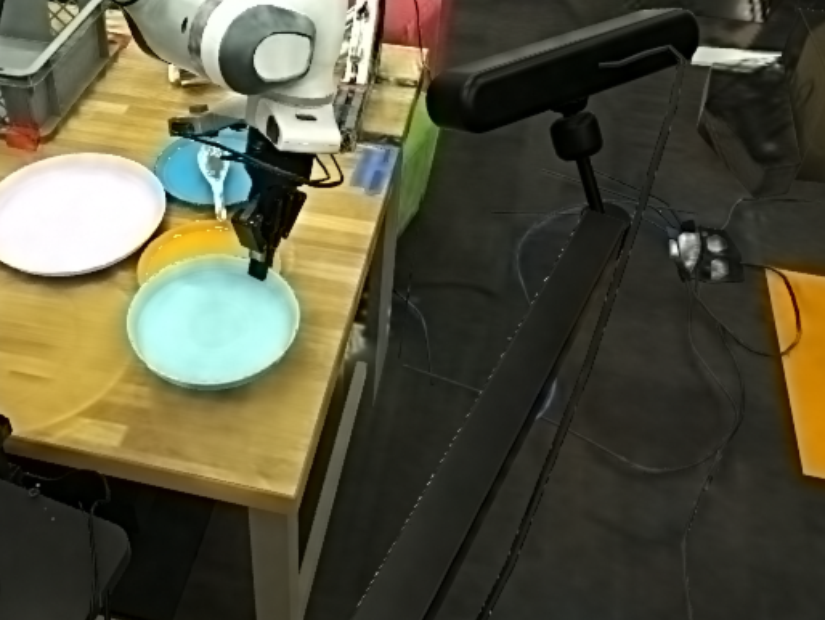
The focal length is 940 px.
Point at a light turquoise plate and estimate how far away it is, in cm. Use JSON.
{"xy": [215, 305], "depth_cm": 104.3}
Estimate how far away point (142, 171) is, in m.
1.301
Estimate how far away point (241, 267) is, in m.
1.077
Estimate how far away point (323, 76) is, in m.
0.952
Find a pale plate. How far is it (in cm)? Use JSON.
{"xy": [87, 188], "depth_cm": 129.3}
